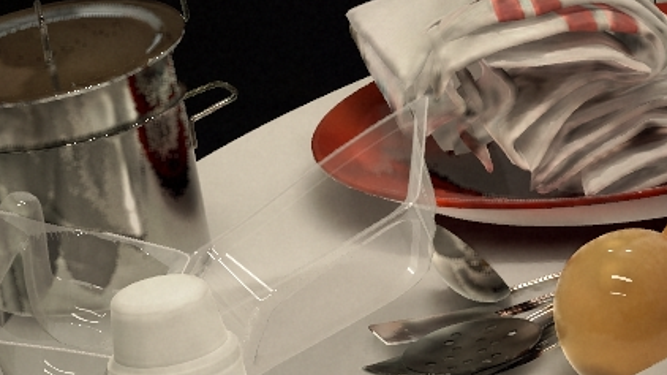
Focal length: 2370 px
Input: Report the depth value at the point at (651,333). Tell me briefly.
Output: Along the camera's viewing axis, the point at (651,333) is 28.3 in out.
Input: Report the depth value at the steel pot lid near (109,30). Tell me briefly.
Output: Along the camera's viewing axis, the steel pot lid near (109,30) is 35.5 in out.
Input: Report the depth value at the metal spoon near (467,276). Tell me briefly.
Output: Along the camera's viewing axis, the metal spoon near (467,276) is 31.9 in out.
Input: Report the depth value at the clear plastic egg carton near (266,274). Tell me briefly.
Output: Along the camera's viewing axis, the clear plastic egg carton near (266,274) is 33.9 in out.
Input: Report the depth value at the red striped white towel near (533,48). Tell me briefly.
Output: Along the camera's viewing axis, the red striped white towel near (533,48) is 34.5 in out.
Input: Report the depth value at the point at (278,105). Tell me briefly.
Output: Along the camera's viewing axis, the point at (278,105) is 61.7 in out.
